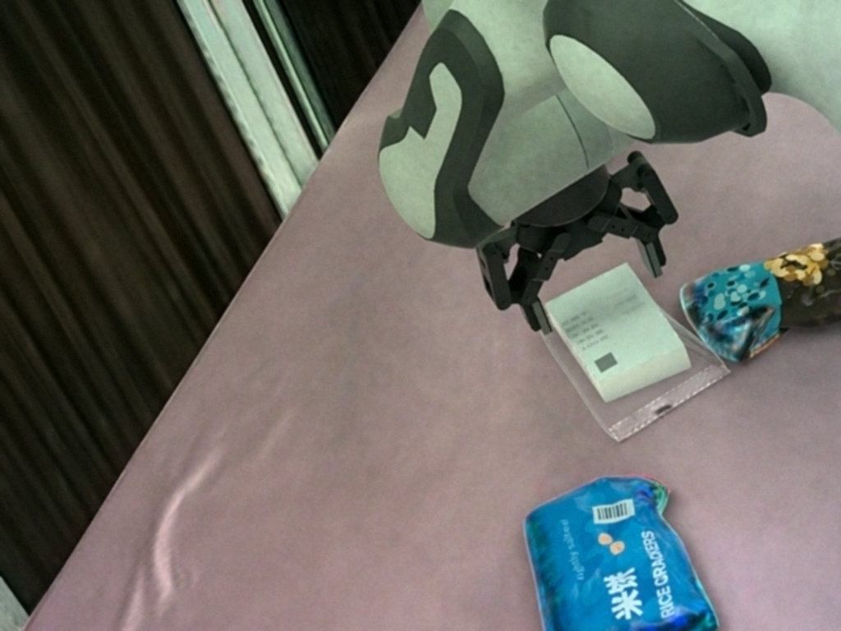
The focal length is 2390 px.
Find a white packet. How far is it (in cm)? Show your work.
Position in the image: (641, 375)
Edge pixels: (571, 382), (669, 316)
Apparent size = √((669 − 571)² + (382 − 316)²) = 118 px
Actual size ≈ 8.9 cm
Depth = focal length × actual size / apparent size = 2390 × 8.9 / 118 = 180.3 cm
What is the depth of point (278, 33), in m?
2.579
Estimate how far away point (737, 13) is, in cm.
108.4
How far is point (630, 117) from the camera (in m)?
1.116
